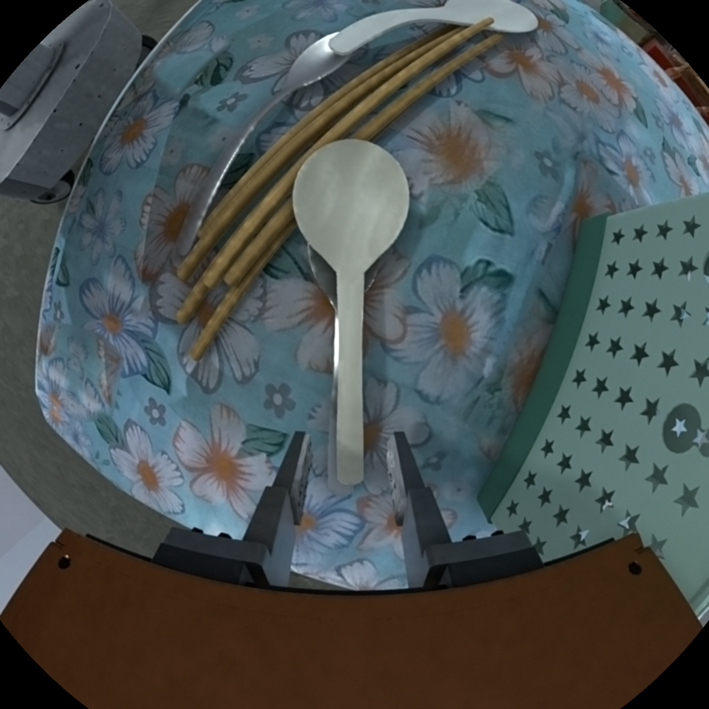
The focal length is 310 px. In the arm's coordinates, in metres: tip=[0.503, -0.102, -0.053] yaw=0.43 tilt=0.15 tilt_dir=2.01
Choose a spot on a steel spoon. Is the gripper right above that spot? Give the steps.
Steel spoon: at (326, 61)
Going straight down, the gripper lands at: (350, 436)
Offset right in the image ≈ -0.014 m
Offset up in the image ≈ 0.212 m
Image right, in the arm's axes = (cos(yaw), sin(yaw)) = (cos(0.43), sin(0.43)) = (0.909, 0.417)
Image up, in the arm's axes = (-sin(yaw), cos(yaw)) = (-0.417, 0.909)
Move = offset right × image right + offset up × image up = -0.014 × (0.909, 0.417) + 0.212 × (-0.417, 0.909) = (-0.101, 0.187) m
Goal = tip + move = (0.503, -0.102) + (-0.101, 0.187) = (0.402, 0.085) m
Length of the move = √((-0.101)² + 0.187²) = 0.213 m
Lined up (within 0.02 m)? 0.213 ≥ 0.02, so no
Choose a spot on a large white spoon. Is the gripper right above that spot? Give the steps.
Large white spoon: at (350, 42)
Going straight down, the gripper lands at: (350, 436)
Offset right in the image ≈ 0.001 m
Offset up in the image ≈ 0.210 m
Image right, in the arm's axes = (cos(yaw), sin(yaw)) = (cos(0.43), sin(0.43)) = (0.909, 0.417)
Image up, in the arm's axes = (-sin(yaw), cos(yaw)) = (-0.417, 0.909)
Move = offset right × image right + offset up × image up = 0.001 × (0.909, 0.417) + 0.210 × (-0.417, 0.909) = (-0.087, 0.191) m
Goal = tip + move = (0.503, -0.102) + (-0.087, 0.191) = (0.416, 0.089) m
Length of the move = √((-0.087)² + 0.191²) = 0.210 m
Lined up (within 0.02 m)? 0.210 ≥ 0.02, so no
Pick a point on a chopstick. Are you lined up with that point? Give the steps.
Chopstick: at (240, 241)
Going straight down, the gripper lands at: (350, 436)
Offset right in the image ≈ -0.052 m
Offset up in the image ≈ 0.092 m
Image right, in the arm's axes = (cos(yaw), sin(yaw)) = (cos(0.43), sin(0.43)) = (0.909, 0.417)
Image up, in the arm's axes = (-sin(yaw), cos(yaw)) = (-0.417, 0.909)
Move = offset right × image right + offset up × image up = -0.052 × (0.909, 0.417) + 0.092 × (-0.417, 0.909) = (-0.086, 0.062) m
Goal = tip + move = (0.503, -0.102) + (-0.086, 0.062) = (0.417, -0.040) m
Length of the move = √((-0.086)² + 0.062²) = 0.106 m
Lined up (within 0.02 m)? 0.106 ≥ 0.02, so no
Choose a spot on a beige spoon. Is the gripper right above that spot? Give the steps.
Beige spoon: at (355, 179)
Going straight down, the gripper lands at: (350, 436)
Offset right in the image ≈ 0.003 m
Offset up in the image ≈ 0.119 m
Image right, in the arm's axes = (cos(yaw), sin(yaw)) = (cos(0.43), sin(0.43)) = (0.909, 0.417)
Image up, in the arm's axes = (-sin(yaw), cos(yaw)) = (-0.417, 0.909)
Move = offset right × image right + offset up × image up = 0.003 × (0.909, 0.417) + 0.119 × (-0.417, 0.909) = (-0.047, 0.109) m
Goal = tip + move = (0.503, -0.102) + (-0.047, 0.109) = (0.456, 0.007) m
Length of the move = √((-0.047)² + 0.109²) = 0.119 m
Lined up (within 0.02 m)? 0.119 ≥ 0.02, so no
